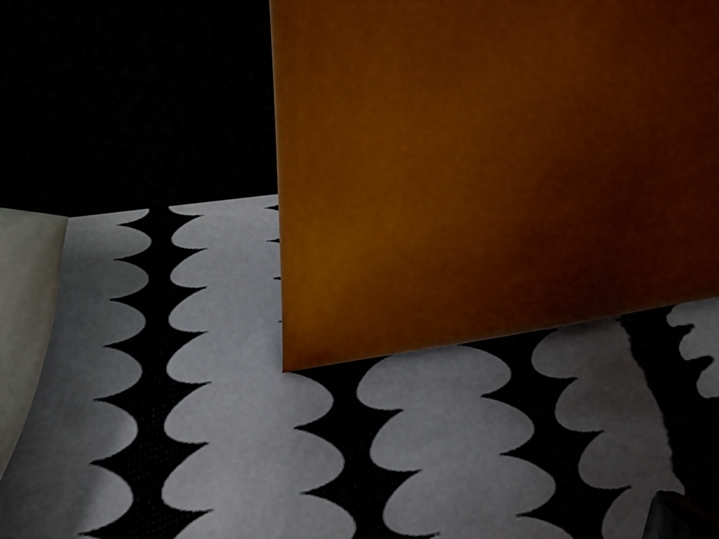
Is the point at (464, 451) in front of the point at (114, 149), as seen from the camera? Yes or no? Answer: Yes
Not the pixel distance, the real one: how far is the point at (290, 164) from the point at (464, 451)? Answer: 4.4 inches
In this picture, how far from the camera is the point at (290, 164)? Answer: 7.7 inches
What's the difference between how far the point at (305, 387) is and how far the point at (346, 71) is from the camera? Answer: 2.7 inches
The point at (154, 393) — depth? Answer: 9.3 inches
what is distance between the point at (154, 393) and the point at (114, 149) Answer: 4.4 inches
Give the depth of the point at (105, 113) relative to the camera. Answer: 10.7 inches
